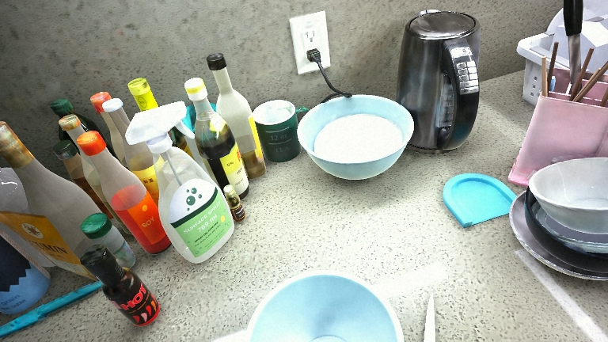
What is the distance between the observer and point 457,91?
0.58m

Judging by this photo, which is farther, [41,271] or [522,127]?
[522,127]

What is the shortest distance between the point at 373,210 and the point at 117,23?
0.55 m

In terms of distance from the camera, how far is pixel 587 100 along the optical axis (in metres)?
0.56

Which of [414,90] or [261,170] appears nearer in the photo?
[414,90]

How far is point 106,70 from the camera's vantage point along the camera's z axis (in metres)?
0.67

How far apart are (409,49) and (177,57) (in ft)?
1.40

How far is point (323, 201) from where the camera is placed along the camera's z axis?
0.69 meters

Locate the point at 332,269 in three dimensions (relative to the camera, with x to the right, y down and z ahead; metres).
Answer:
(0.045, 0.157, 0.584)

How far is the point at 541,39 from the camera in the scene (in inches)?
30.58

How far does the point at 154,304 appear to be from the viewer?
1.820 ft

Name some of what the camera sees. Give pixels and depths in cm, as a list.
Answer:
- sauce bottle (143, 225): 59.9 cm
- turquoise slab (469, 202): 64.1 cm
- clear spray bottle (186, 186): 54.9 cm
- light blue bowl (305, 136): 73.0 cm

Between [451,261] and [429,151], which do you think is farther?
[429,151]

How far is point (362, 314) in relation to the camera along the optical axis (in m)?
0.49

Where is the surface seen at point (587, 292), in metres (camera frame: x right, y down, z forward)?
(0.389, 0.167, 0.502)

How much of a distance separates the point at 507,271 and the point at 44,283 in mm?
754

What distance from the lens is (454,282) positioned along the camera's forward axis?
1.770 ft

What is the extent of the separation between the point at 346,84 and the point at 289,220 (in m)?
0.34
